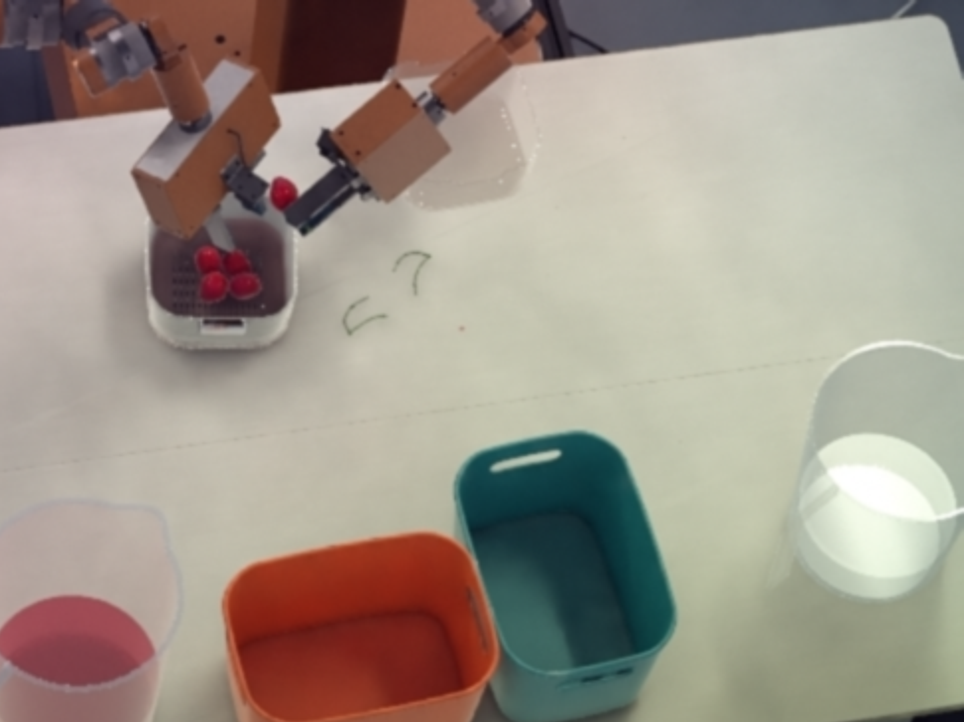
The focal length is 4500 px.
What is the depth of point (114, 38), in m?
4.194
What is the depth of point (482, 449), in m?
4.541
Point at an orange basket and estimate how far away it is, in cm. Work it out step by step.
Pixel: (294, 631)
Opposite edges: (228, 678), (493, 625)
Apparent span = √((493 - 228)² + (678 - 625)²) = 270 px
True span ≈ 25.9 cm
Depth = focal length × true span / apparent span = 4500 × 25.9 / 270 = 431.7 cm
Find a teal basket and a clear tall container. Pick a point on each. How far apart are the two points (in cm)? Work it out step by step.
Teal basket: at (564, 639), depth ≈ 444.6 cm
Clear tall container: at (873, 481), depth ≈ 448.7 cm
Offset in the image plane ≈ 34.8 cm
Depth offset = 448.7 - 444.6 = 4.1 cm
Straight-line distance = √(offset in the image plane² + depth offset²) = √(34.8² + 4.1²) = 35.0 cm
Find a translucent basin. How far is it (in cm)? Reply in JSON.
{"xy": [179, 270], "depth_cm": 457.6}
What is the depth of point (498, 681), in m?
4.361
